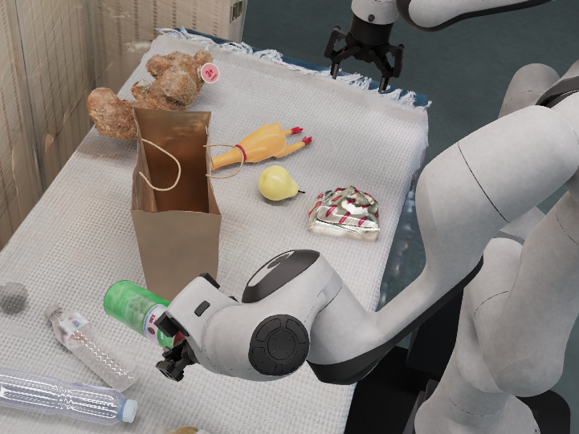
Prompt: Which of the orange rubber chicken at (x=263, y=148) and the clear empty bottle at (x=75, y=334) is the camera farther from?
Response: I think the orange rubber chicken.

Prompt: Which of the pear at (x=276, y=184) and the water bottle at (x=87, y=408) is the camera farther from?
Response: I think the pear.

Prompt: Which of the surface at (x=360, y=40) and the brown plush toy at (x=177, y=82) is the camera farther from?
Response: I think the brown plush toy at (x=177, y=82).

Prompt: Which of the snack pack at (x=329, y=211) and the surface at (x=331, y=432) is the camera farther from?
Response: I think the snack pack at (x=329, y=211).

